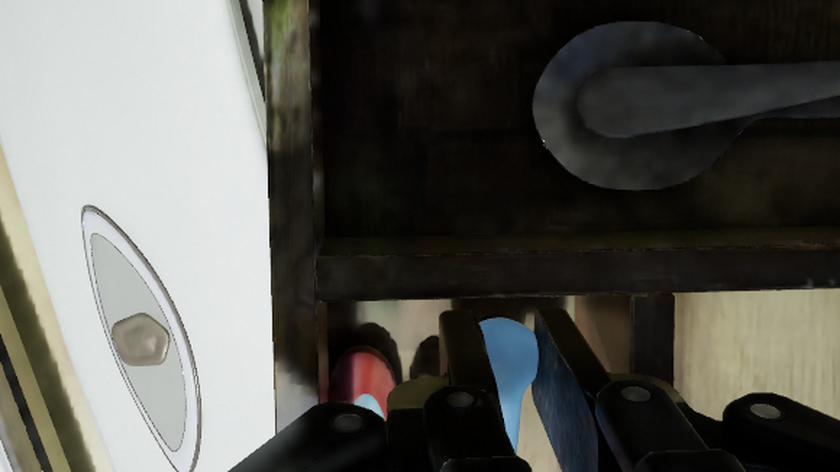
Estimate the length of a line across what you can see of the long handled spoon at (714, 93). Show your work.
Real size ≈ 1.3 cm
Edges: (712, 65), (716, 121)
Size in pixels = √((716 − 712)² + (121 − 65)²) = 56 px
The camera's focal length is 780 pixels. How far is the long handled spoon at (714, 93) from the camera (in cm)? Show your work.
Distance from the camera = focal length × real size ÷ size in pixels = 780 × 1.3 ÷ 56 = 18.1 cm
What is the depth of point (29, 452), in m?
0.302
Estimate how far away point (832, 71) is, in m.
0.173
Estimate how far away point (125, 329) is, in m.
0.258
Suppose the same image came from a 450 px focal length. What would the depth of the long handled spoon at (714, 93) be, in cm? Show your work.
Distance from the camera = focal length × real size ÷ size in pixels = 450 × 1.3 ÷ 56 = 10.4 cm
